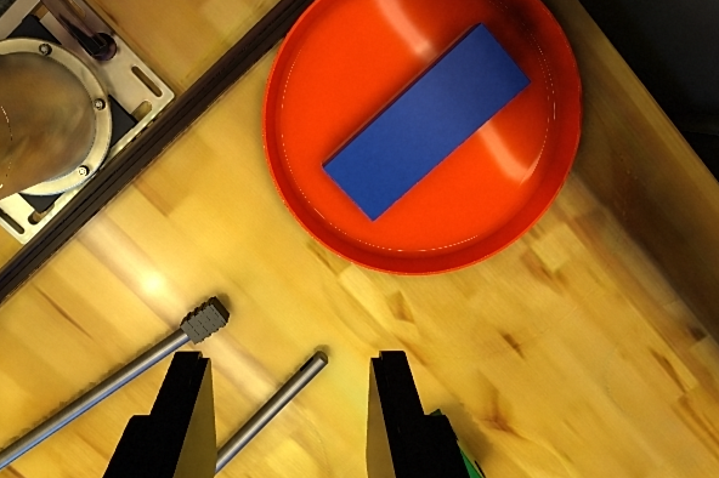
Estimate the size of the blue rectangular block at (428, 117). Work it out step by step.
Real span: about 15.9 cm
Edges: (345, 191), (505, 49)
Apparent span = sqrt((505 - 345)^2 + (191 - 49)^2) = 214 px
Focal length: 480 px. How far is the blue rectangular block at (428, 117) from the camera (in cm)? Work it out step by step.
Distance from the camera = focal length * real span / apparent span = 480 * 15.9 / 214 = 35.7 cm
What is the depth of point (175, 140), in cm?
39.7
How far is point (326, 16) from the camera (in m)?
0.376
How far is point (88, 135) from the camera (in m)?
0.367
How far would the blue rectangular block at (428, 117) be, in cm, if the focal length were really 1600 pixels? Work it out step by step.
Distance from the camera = focal length * real span / apparent span = 1600 * 15.9 / 214 = 118.9 cm
